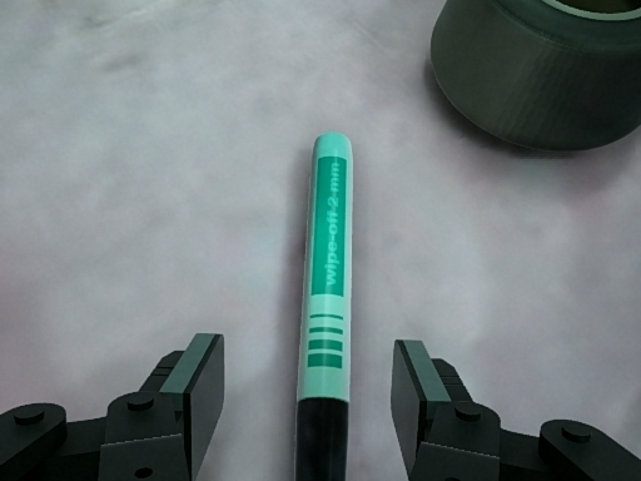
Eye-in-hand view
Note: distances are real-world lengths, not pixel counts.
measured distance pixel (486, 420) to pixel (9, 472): 0.083 m
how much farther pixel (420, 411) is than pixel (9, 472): 0.026 m
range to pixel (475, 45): 0.217 m
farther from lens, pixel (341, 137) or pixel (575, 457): pixel (341, 137)
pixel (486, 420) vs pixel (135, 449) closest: pixel (135, 449)
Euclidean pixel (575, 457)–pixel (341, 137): 0.149 m
